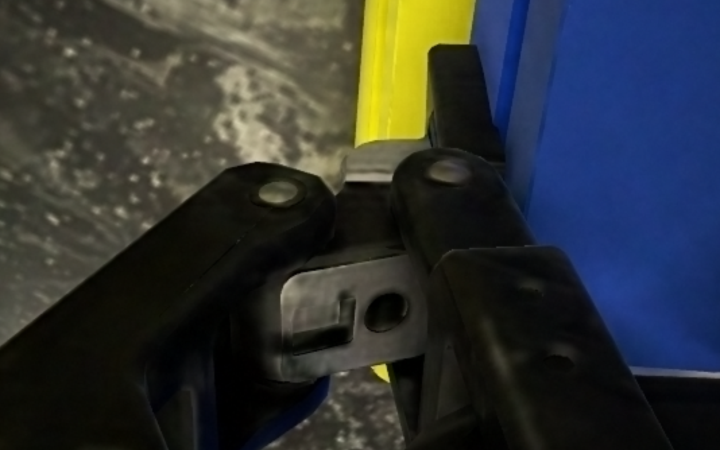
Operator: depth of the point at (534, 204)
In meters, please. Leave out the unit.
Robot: 0.121
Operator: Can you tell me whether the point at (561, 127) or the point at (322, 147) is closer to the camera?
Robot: point at (561, 127)
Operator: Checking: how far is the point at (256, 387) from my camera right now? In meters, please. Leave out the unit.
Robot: 0.126
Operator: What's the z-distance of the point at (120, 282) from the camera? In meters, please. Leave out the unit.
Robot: 0.102
